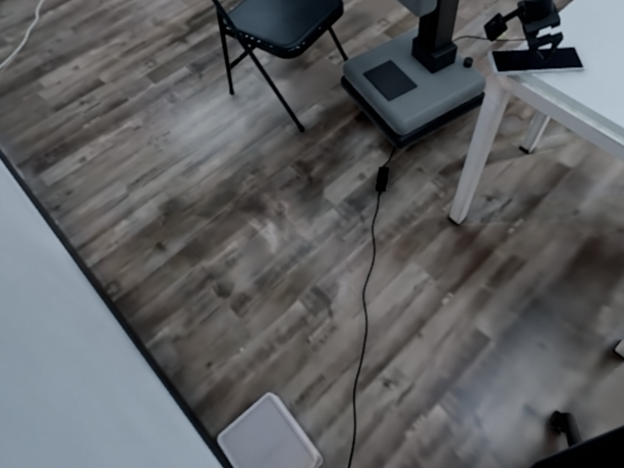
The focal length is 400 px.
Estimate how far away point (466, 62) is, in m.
1.692
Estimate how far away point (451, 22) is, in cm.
156.9
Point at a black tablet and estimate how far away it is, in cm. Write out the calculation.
Location: (503, 65)
Edge pixels: (490, 63), (583, 58)
Size in pixels = √((583 - 490)² + (63 - 58)²) = 93 px
Physical size ≈ 21.7 cm
Depth = focal length · physical size / size in pixels = 400 · 21.7 / 93 = 93.3 cm
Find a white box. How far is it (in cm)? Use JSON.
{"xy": [263, 467], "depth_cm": 116.5}
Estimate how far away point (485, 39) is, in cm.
210.3
